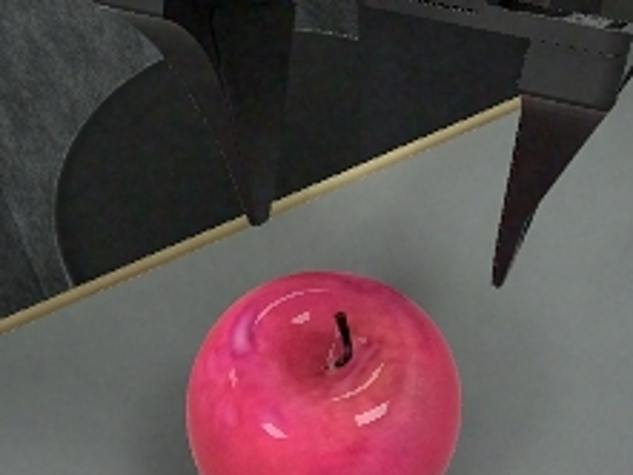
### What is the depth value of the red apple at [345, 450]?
The camera is 331 millimetres from the red apple at [345, 450].

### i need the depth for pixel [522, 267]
Pixel [522, 267] sits about 445 millimetres away.

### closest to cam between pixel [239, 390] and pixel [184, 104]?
Pixel [239, 390] is closest.

